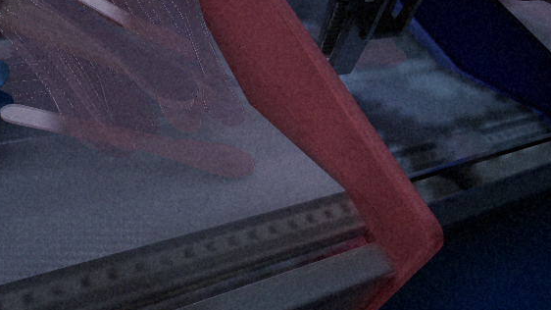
Distance to the navy board located at (501, 61) exceeds distance to the pink end board located at (256, 29) by how much?
Options: 134 millimeters | 206 millimeters
134 millimeters
Going by depth from the camera, is the spot at pixel (227, 255) the nearer one relative to the spot at pixel (542, 146)?
Options: No | Yes
Yes
Estimate depth: the spot at pixel (24, 137).
Options: 270 millimeters | 536 millimeters
270 millimeters
The spot at pixel (501, 109) is how far from the camera?
Options: 92 millimeters | 195 millimeters | 417 millimeters | 889 millimeters
417 millimeters
quick check: the spot at pixel (234, 64) or the spot at pixel (104, 203) closer to cam?
Options: the spot at pixel (104, 203) | the spot at pixel (234, 64)
the spot at pixel (104, 203)
Find the distance between the spot at pixel (227, 255) and the spot at pixel (242, 216).
Options: 33 millimeters | 21 millimeters
21 millimeters
How far into the scene is the spot at pixel (242, 216), counting from the camera?
Options: 142 millimeters | 221 millimeters | 91 millimeters
221 millimeters
